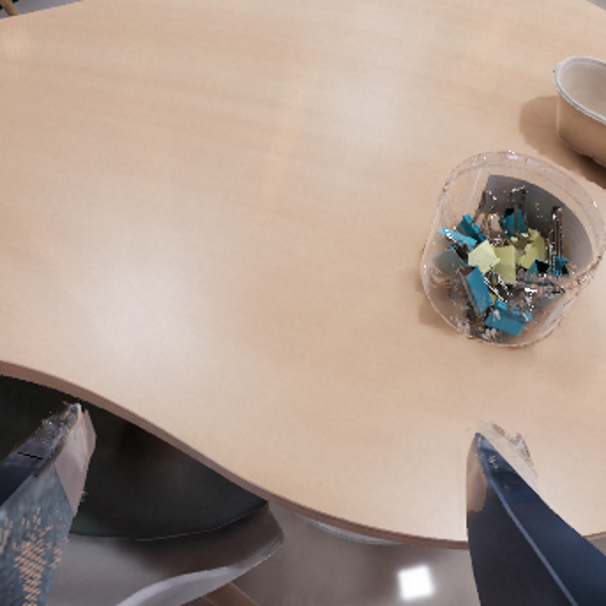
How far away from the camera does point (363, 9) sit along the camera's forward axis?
21.19 inches

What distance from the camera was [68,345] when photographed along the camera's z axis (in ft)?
0.967

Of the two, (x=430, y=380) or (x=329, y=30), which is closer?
(x=430, y=380)

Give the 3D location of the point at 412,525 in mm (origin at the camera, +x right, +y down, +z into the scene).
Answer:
(53, 110, 242)

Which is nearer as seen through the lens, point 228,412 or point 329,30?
point 228,412

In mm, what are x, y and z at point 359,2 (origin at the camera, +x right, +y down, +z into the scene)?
(65, -352, 550)

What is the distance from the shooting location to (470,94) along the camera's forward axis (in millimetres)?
445

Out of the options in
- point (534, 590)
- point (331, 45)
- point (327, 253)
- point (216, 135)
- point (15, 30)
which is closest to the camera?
point (534, 590)

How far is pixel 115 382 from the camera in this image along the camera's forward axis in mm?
283

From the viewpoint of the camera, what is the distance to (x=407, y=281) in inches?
12.77

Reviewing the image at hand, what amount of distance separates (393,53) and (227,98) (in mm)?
178

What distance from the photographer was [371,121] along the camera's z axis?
41.5 centimetres

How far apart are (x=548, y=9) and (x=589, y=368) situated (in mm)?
546

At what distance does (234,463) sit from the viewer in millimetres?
260

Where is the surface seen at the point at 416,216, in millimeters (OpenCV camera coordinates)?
(78, -60, 355)

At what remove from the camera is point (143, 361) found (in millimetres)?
291

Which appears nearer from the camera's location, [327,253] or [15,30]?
[327,253]

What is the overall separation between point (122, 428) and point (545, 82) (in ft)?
1.929

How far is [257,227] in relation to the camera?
13.68 inches

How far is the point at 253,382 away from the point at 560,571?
227mm

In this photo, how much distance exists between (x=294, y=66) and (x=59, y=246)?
10.76 inches

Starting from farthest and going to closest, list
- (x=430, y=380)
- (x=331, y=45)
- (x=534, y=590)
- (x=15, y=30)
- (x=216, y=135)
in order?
(x=15, y=30) > (x=331, y=45) > (x=216, y=135) > (x=430, y=380) > (x=534, y=590)

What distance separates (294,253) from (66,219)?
0.549 ft
